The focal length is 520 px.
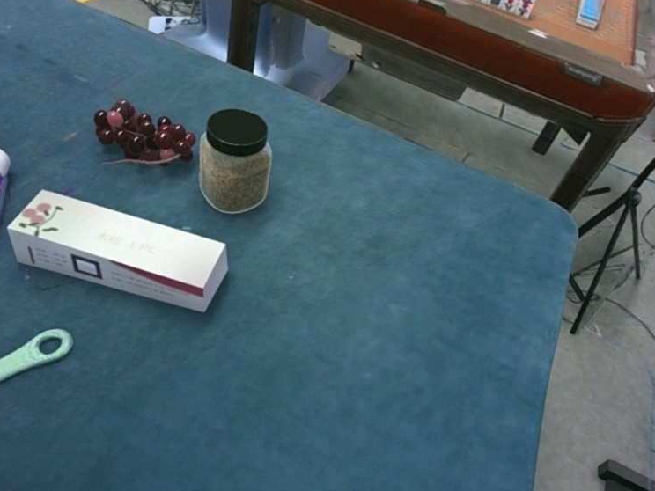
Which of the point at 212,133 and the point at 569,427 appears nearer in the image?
the point at 212,133

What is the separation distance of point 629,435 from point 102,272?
1431 millimetres

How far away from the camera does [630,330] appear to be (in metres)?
1.634

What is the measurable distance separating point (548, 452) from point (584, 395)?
0.760ft

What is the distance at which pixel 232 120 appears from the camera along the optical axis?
560 mm

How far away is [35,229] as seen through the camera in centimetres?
48.5

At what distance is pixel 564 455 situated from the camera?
130.9 cm

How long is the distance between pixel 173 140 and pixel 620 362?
1474 millimetres

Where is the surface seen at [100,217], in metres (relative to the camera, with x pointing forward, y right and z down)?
(0.508, -0.222, -0.027)

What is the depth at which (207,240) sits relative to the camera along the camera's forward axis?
51.4cm

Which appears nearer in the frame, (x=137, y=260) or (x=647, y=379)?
(x=137, y=260)

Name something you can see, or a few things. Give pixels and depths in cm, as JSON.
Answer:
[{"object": "red grapes", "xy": [126, 112], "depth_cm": 63.1}, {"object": "light green brush", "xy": [27, 352], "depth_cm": 44.8}, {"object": "long white carton", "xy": [177, 257], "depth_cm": 49.4}, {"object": "glass jar", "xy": [231, 177], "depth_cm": 55.5}, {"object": "blue white block", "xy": [592, 10], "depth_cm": 123.2}]

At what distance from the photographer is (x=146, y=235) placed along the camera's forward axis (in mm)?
504

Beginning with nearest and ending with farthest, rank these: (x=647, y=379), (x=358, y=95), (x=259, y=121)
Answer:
(x=259, y=121), (x=647, y=379), (x=358, y=95)

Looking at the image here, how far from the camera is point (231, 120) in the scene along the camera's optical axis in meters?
0.559

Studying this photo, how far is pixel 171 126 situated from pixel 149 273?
0.762ft

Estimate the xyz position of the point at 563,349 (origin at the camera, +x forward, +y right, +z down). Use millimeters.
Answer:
(1532, 694, 307)

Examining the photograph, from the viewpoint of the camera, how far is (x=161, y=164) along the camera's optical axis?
62.9cm
